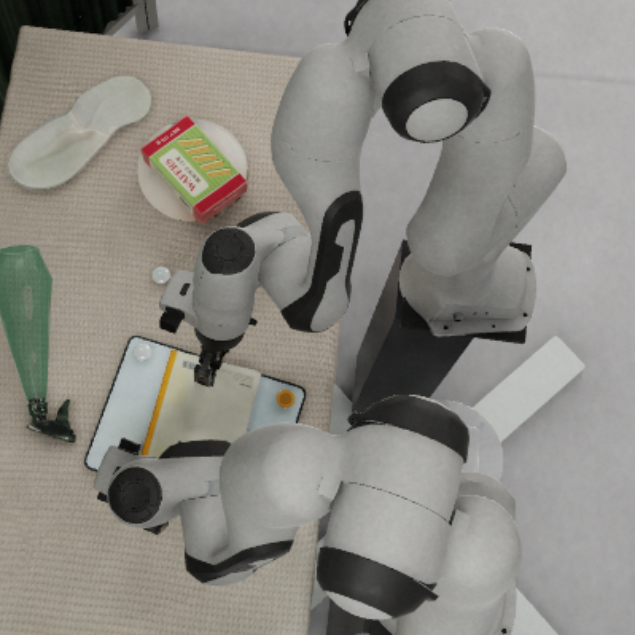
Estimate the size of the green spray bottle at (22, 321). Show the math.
Real size ≈ 22.0 cm
Endpoints: (22, 245), (22, 385)
Size in the image = 385 - 245 = 140 px
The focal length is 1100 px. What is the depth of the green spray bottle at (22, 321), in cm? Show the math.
Depth = focal length * real size / size in the image = 1100 * 22.0 / 140 = 172.9 cm
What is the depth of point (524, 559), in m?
2.393
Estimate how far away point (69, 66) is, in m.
1.928
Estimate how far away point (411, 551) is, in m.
1.010
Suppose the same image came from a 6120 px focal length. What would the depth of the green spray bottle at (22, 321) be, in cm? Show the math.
Depth = focal length * real size / size in the image = 6120 * 22.0 / 140 = 961.7 cm
